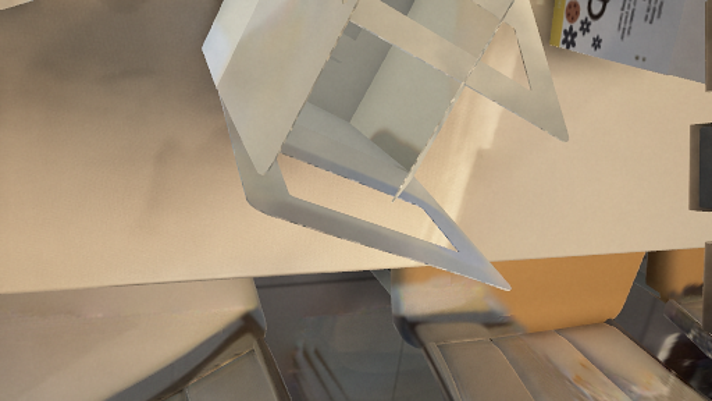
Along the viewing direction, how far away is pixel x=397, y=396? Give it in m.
approx. 1.461m
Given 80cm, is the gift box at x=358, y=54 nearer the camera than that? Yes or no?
yes
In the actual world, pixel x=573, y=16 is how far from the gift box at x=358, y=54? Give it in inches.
approx. 5.6in
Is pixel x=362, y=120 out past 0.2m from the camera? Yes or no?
yes
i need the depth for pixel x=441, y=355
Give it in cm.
approx. 77.5cm
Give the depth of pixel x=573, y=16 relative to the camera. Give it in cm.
approx. 35.9cm
